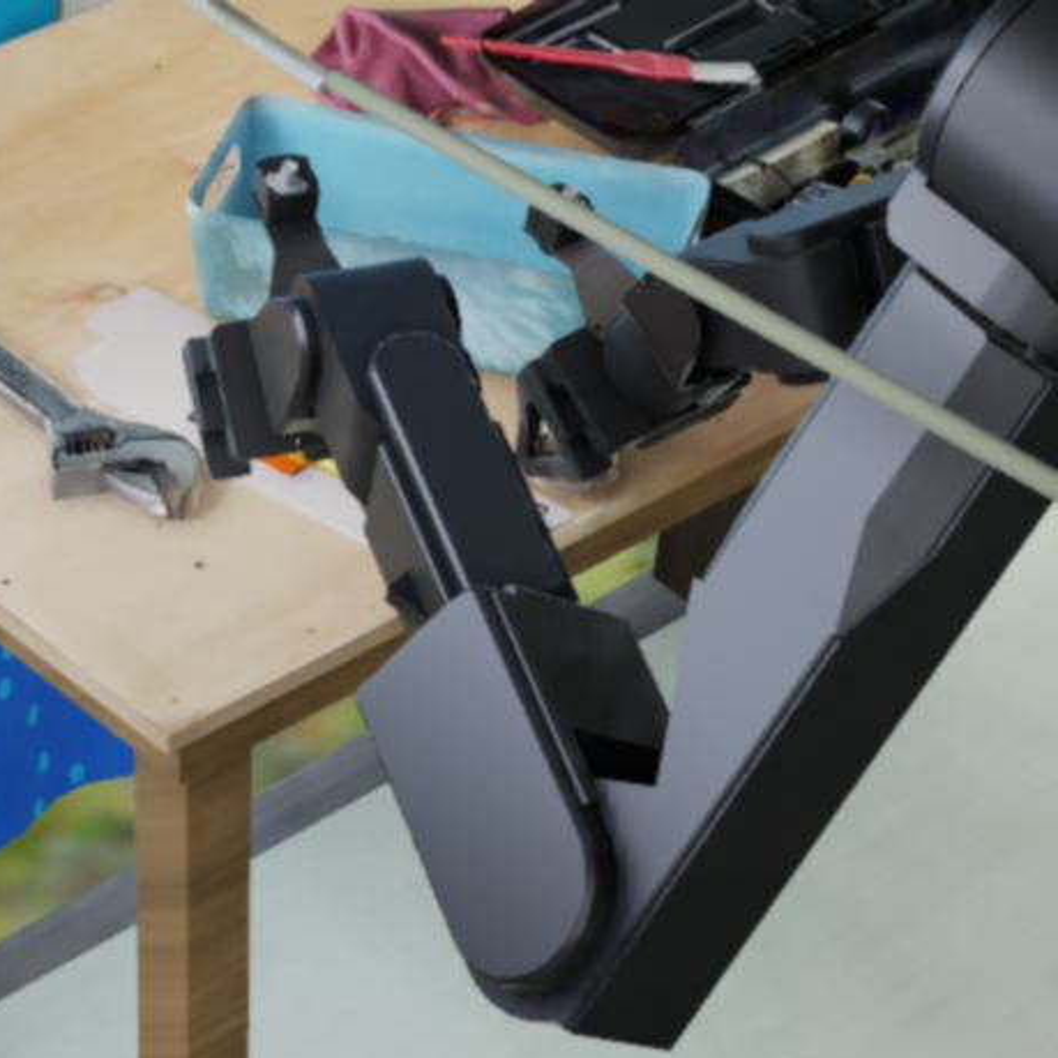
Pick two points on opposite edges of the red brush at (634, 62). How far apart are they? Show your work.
True size ≈ 15.5 cm
Endpoints: (486, 46), (751, 76)
Size in the image = √((751 - 486)² + (76 - 46)²) = 267 px
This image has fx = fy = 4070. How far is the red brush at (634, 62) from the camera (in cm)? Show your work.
Depth = focal length · true size / size in the image = 4070 · 15.5 / 267 = 236.3 cm
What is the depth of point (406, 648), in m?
1.68
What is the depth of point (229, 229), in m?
2.22
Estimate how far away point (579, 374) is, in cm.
207.0
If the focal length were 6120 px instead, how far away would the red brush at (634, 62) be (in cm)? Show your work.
Depth = focal length · true size / size in the image = 6120 · 15.5 / 267 = 355.3 cm
